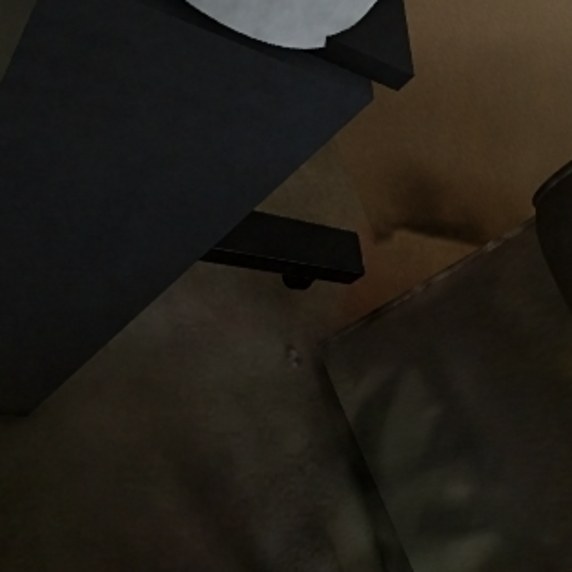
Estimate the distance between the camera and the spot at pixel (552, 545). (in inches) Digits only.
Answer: 30.1
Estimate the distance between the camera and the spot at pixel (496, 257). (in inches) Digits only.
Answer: 30.0
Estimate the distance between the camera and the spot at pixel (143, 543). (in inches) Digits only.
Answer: 30.6
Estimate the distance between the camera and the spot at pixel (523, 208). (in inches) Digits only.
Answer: 55.0
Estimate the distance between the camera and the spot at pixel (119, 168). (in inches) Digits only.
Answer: 15.5
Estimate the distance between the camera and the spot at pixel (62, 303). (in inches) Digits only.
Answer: 20.9
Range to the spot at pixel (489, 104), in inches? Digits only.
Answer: 57.3
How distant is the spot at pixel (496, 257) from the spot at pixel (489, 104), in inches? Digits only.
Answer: 30.5
